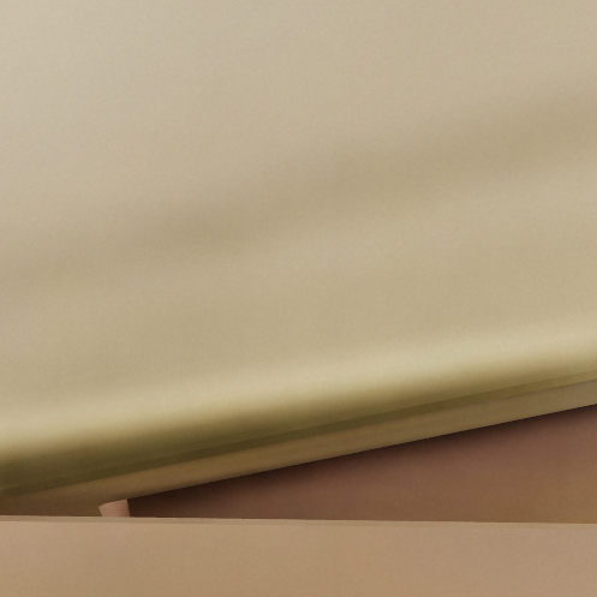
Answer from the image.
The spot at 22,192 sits ten centimetres from the camera.
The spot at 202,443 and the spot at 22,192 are two centimetres apart.
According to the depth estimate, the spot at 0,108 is ten centimetres from the camera.
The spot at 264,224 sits ten centimetres from the camera.
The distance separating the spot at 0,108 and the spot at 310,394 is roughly three centimetres.
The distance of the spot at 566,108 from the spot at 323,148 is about two centimetres.
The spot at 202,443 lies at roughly nine centimetres from the camera.
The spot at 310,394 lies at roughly nine centimetres from the camera.
